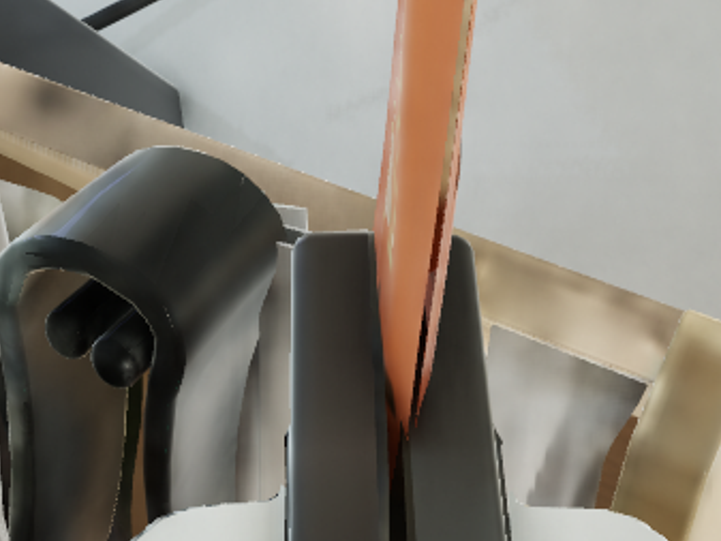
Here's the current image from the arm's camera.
**What's farther from the viewpoint: the black utensils at <142, 287> or the spot at <533, 69>?**
spot at <533, 69>

**Distance of the spot at <709, 311> from the lens in mm? Just the number.**
558

**I'd like the distance from the camera to the spot at <482, 289>. Give it in mm. Just the number.**
166

**Ranking the spot at <97, 120> and the spot at <140, 345> by distance from the camera, which comes out farther?**
spot at <97, 120>

**distance the spot at <97, 120> and the spot at <140, 345>
Give it in mm. Just the number.**
41

